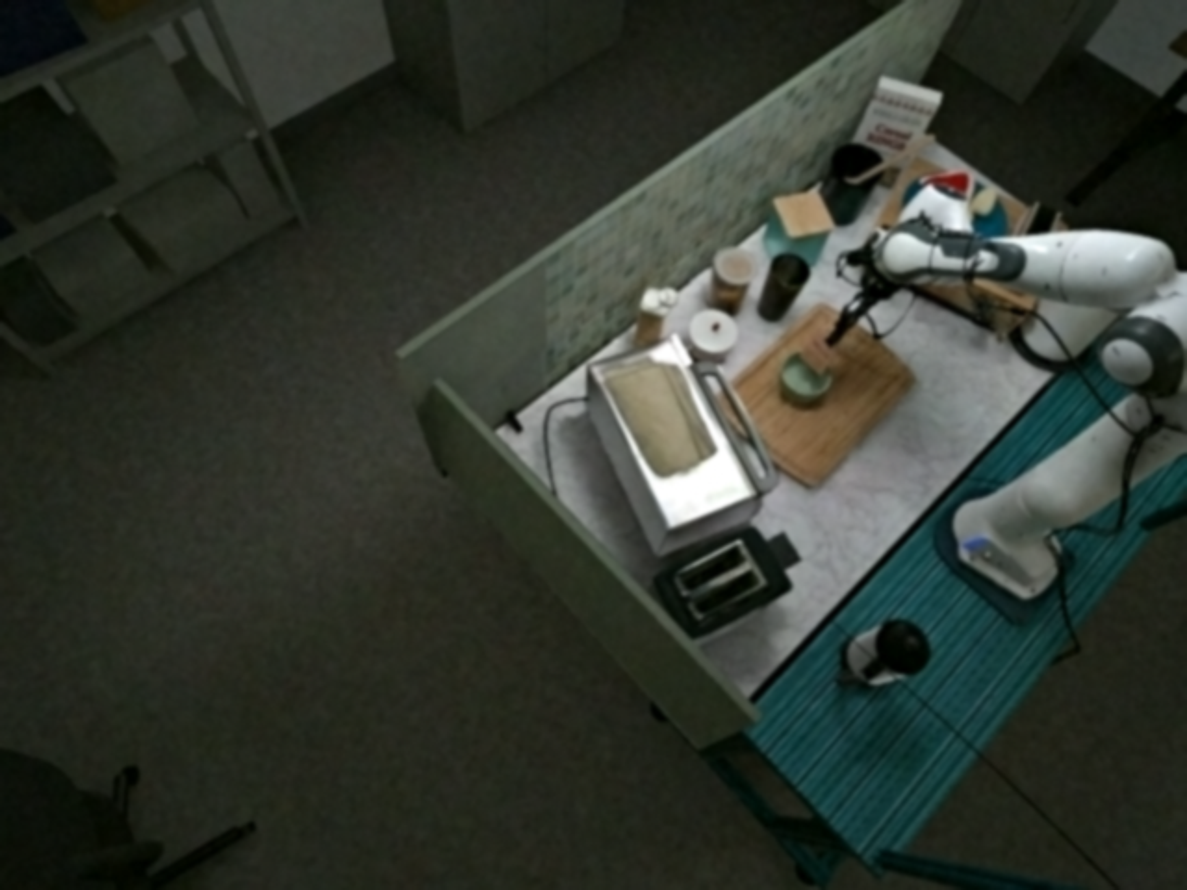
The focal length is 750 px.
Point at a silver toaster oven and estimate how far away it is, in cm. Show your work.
Location: (690, 495)
Endpoints: (614, 354), (688, 542)
Size in pixels = √((688 - 614)² + (542 - 354)²) = 202 px
True size ≈ 40.4 cm
Depth = focal length × true size / size in pixels = 750 × 40.4 / 202 = 150.0 cm
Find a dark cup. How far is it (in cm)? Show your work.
Location: (781, 286)
Endpoints: (765, 320), (797, 256)
Size in pixels = √((797 - 765)² + (320 - 256)²) = 72 px
True size ≈ 16.9 cm
Depth = focal length × true size / size in pixels = 750 × 16.9 / 72 = 176.0 cm
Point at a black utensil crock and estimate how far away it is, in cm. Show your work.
Location: (835, 193)
Endpoints: (825, 170), (870, 196)
Size in pixels = √((870 - 825)² + (196 - 170)²) = 52 px
True size ≈ 12.8 cm
Depth = focal length × true size / size in pixels = 750 × 12.8 / 52 = 184.6 cm
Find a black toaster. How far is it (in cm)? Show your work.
Location: (700, 590)
Endpoints: (705, 545), (750, 617)
Size in pixels = √((750 - 705)² + (617 - 545)²) = 85 px
True size ≈ 15.4 cm
Depth = focal length × true size / size in pixels = 750 × 15.4 / 85 = 135.9 cm
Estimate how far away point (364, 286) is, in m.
2.835
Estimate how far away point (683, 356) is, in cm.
153.5
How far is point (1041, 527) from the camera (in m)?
1.408
